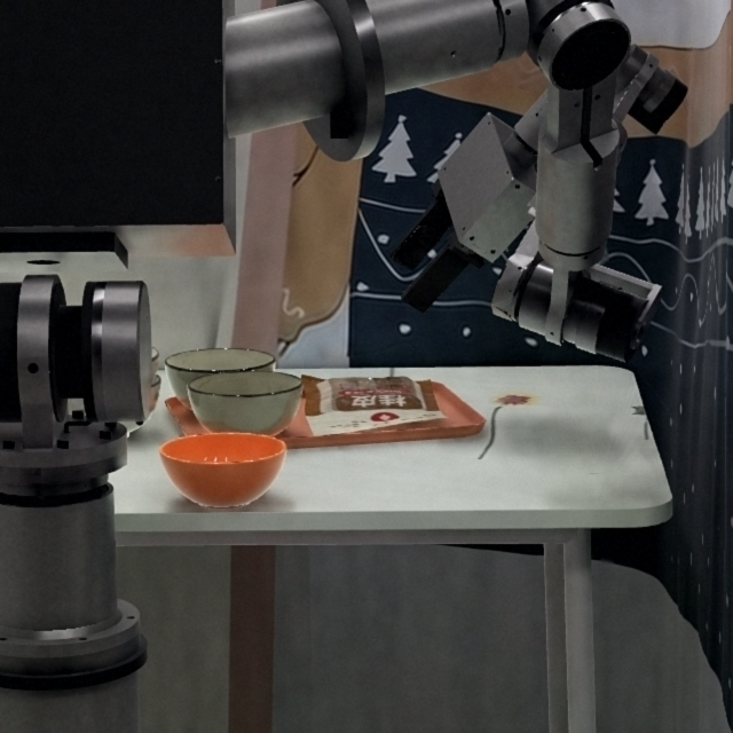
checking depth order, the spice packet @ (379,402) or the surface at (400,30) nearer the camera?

the surface at (400,30)

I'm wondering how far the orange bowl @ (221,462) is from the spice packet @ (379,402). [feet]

1.0 feet

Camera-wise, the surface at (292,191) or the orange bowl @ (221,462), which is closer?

the orange bowl @ (221,462)

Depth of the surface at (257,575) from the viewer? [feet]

9.3 feet

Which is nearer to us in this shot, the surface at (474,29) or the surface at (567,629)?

the surface at (474,29)

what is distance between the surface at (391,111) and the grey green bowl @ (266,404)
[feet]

1.6 feet

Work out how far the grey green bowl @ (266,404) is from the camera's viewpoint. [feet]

7.8 feet

